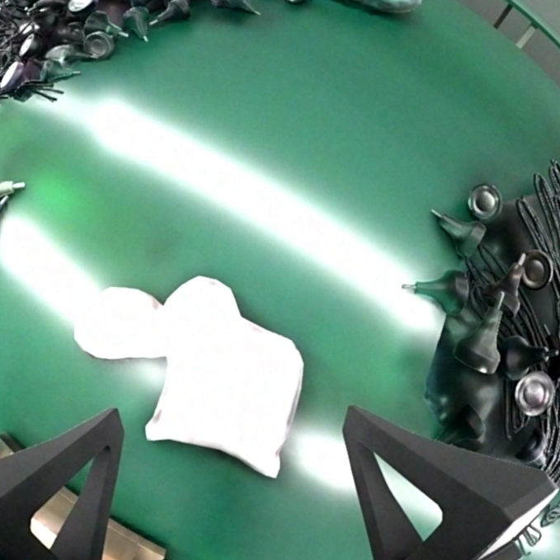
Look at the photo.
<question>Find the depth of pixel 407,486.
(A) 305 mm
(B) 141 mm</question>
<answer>B</answer>
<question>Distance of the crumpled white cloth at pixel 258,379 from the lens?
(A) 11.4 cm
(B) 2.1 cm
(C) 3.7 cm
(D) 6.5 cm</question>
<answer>A</answer>
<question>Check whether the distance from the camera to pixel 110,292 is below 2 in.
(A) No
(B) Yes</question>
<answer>A</answer>
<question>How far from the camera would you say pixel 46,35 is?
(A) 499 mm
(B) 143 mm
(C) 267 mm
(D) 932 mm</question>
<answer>B</answer>
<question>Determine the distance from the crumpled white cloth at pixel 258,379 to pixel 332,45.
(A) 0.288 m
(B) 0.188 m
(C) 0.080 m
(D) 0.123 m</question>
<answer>A</answer>
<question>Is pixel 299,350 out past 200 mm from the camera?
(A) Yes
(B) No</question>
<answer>B</answer>
